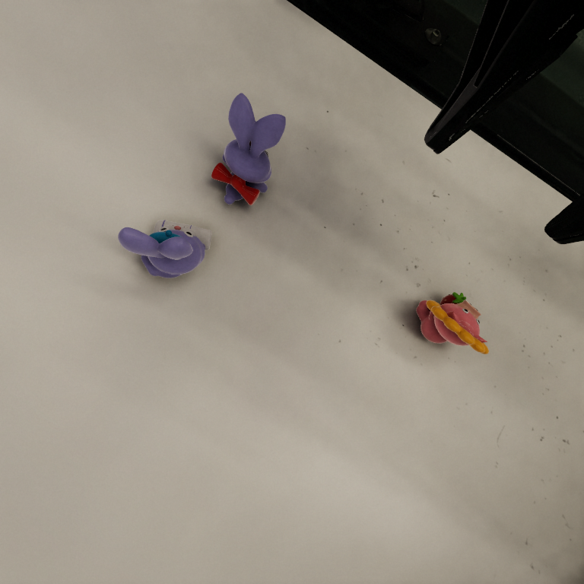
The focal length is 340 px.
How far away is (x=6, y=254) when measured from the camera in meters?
0.235

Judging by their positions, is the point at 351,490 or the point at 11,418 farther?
the point at 351,490

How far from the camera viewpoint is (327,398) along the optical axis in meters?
0.271

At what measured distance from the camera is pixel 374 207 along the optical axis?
1.069ft

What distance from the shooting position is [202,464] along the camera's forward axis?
23.7 cm

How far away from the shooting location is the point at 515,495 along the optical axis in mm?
295

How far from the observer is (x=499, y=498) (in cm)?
29.1

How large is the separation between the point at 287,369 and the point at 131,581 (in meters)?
0.161

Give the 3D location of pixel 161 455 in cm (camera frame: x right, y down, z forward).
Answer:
(-8.8, 11.0, 23.2)

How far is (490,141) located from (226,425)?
0.427m

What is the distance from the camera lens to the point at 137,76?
0.292 meters

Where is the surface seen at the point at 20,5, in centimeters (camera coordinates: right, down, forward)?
(-22.1, -23.2, 27.9)

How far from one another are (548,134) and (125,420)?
548mm

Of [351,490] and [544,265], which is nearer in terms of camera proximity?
[351,490]

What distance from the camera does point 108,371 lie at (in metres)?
0.235

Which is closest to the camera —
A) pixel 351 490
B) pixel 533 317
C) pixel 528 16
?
pixel 528 16

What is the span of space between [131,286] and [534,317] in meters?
0.375
